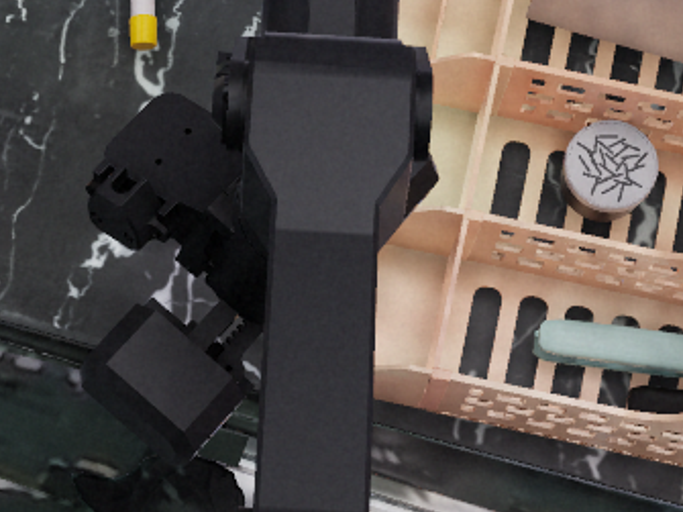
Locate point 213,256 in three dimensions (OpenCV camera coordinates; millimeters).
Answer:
(-55, 0, 1008)

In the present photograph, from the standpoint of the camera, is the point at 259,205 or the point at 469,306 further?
the point at 469,306

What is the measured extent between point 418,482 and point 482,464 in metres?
0.03

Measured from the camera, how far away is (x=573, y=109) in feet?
4.00

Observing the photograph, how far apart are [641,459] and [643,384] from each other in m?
0.04

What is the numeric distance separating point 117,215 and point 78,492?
9.99 inches

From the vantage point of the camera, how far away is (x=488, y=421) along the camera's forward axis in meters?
1.21

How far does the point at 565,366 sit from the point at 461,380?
11.3cm

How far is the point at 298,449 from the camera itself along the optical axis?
788mm

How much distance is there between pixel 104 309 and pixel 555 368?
0.774ft

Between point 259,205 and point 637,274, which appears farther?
point 637,274

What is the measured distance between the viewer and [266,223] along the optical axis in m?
0.86

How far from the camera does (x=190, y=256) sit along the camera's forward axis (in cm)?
100.3

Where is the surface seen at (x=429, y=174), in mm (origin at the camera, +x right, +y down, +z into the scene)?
(39, -37, 1061)

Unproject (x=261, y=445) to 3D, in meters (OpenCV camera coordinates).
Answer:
(-0.027, 0.064, 0.789)

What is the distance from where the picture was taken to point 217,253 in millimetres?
1001

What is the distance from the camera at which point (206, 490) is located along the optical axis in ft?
3.93

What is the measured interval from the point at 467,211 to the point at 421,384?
0.09 m

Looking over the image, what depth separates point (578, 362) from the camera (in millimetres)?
1219

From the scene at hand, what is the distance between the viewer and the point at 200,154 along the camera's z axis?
1005 mm
